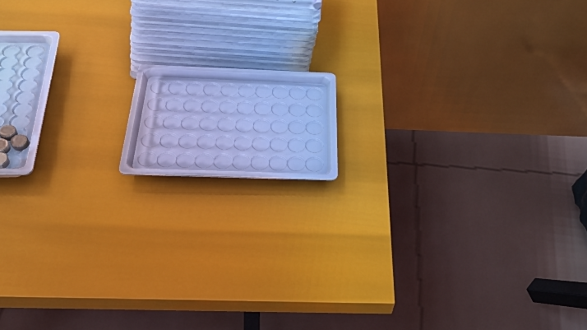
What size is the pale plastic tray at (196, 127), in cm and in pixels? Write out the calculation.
Actual size ≈ 14.5 cm
Edge pixels: (128, 119), (336, 125)
Size in pixels = √((336 - 128)² + (125 - 119)²) = 208 px
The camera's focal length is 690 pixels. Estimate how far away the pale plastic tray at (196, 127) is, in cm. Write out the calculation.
Depth = focal length · actual size / size in pixels = 690 · 14.5 / 208 = 48.1 cm
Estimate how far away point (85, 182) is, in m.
0.470
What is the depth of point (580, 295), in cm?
97.5
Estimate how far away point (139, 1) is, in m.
0.480
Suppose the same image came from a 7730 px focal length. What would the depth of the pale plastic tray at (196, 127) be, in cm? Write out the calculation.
Depth = focal length · actual size / size in pixels = 7730 · 14.5 / 208 = 538.9 cm
